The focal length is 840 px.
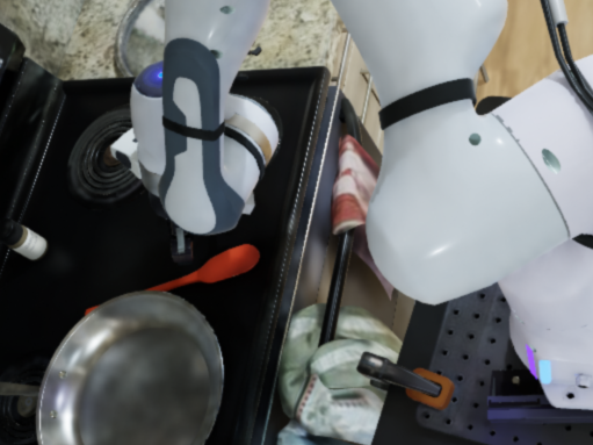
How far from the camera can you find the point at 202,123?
2.826 ft

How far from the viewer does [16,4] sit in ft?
5.367

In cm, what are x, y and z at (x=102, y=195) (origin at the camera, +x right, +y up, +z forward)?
(-33.7, 4.6, 146.9)

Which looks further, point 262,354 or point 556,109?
point 262,354

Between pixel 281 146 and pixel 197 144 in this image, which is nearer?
pixel 197 144

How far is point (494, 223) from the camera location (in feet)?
1.865

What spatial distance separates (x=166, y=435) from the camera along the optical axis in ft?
3.951

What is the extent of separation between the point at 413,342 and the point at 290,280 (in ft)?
1.105

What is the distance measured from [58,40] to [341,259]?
83.2 cm

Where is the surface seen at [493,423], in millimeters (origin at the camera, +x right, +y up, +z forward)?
(216, -220, 910)

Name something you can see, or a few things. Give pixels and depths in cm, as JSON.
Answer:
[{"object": "spice jar", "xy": [21, 242], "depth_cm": 141.4}, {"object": "stove coil", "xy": [110, 159], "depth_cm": 148.4}, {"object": "red spatula", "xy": [228, 262], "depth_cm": 129.8}, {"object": "silver frying pan", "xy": [124, 359], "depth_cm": 128.8}]

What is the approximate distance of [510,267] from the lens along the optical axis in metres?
0.594

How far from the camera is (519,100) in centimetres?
59.5

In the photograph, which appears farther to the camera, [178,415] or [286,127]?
[286,127]

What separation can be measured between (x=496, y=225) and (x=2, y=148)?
1.153 meters

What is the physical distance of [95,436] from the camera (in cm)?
125.1

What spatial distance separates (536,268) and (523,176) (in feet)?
0.481

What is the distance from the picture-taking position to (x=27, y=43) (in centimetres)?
166.3
